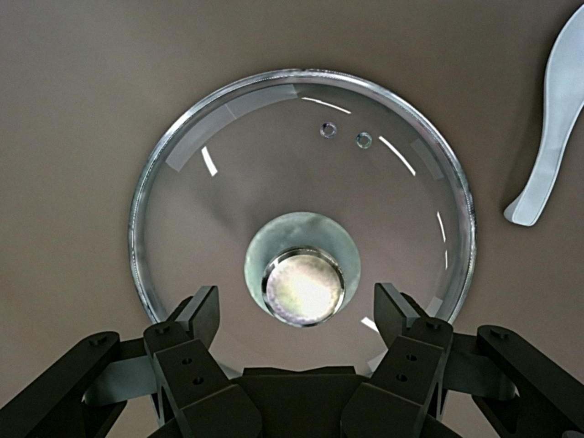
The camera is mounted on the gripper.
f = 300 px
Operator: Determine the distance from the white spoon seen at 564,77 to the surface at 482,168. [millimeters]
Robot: 73 millimeters.
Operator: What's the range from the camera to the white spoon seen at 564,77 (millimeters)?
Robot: 196 millimeters.
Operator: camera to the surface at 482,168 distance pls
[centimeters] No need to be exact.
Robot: 21 centimeters.
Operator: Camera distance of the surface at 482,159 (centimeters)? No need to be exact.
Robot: 21 centimeters.
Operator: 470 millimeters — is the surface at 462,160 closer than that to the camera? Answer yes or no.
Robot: Yes.
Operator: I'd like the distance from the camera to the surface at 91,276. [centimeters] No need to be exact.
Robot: 23 centimeters.
